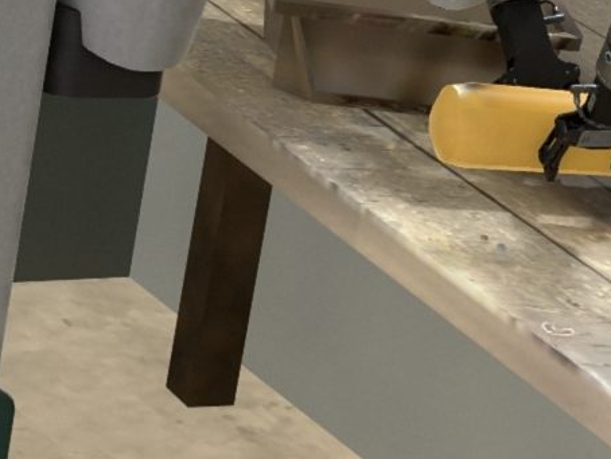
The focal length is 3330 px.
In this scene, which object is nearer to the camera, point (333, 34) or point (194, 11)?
point (194, 11)

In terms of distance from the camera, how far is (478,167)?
3.256 metres

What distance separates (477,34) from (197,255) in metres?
1.572

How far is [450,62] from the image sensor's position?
11.430 ft

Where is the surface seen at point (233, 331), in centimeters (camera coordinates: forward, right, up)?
(497.2, -10.7, -15.3)

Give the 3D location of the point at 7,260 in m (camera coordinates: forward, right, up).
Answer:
(3.262, -0.292, -0.030)

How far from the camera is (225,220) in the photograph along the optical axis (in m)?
4.892

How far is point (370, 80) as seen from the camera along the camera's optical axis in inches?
137.50

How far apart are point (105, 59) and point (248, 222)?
1.687m

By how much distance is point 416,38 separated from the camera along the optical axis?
3459 mm

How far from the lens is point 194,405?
4.989 meters

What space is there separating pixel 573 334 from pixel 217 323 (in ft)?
6.763

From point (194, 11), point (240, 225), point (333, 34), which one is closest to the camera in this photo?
point (194, 11)

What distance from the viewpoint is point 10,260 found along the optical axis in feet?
10.709

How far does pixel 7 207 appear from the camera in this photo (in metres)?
3.241

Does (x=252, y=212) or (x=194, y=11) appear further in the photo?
(x=252, y=212)

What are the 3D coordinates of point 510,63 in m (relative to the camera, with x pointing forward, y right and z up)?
(3.361, 0.207, 0.167)

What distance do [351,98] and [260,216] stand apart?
1.448m

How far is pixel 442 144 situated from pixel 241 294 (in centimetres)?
174.0

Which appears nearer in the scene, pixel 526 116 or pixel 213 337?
pixel 526 116

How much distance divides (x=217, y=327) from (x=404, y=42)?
5.087ft

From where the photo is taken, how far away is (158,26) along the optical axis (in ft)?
10.494

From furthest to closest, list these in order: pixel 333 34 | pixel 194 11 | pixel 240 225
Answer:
1. pixel 240 225
2. pixel 333 34
3. pixel 194 11
